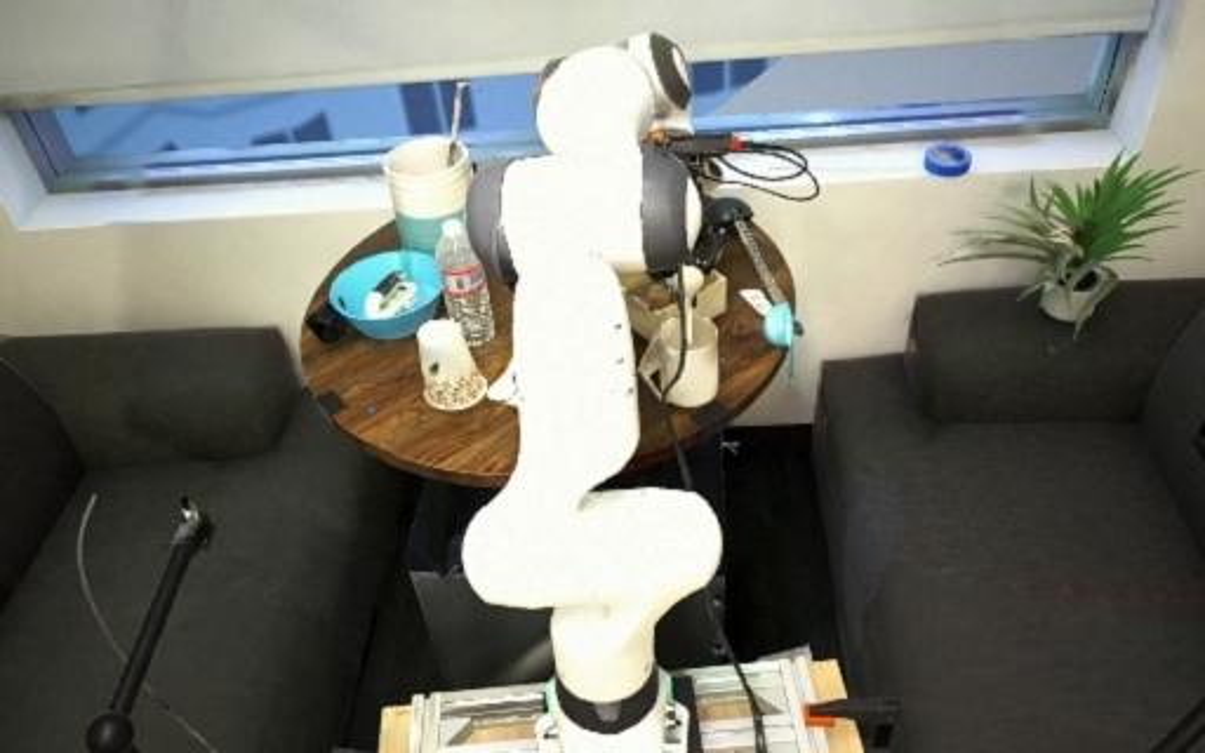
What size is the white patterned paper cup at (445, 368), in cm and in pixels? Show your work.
True span ≈ 13.0 cm
Edges: (425, 325), (465, 409)
Span in pixels = sqrt((465 - 425)^2 + (409 - 325)^2) = 93 px
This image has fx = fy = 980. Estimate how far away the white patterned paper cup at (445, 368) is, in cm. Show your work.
Depth = focal length * true span / span in pixels = 980 * 13.0 / 93 = 137.0 cm
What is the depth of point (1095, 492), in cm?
197.0
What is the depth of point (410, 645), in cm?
228.1
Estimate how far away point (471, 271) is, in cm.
137.4
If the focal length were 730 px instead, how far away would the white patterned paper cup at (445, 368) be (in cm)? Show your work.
Depth = focal length * true span / span in pixels = 730 * 13.0 / 93 = 102.0 cm
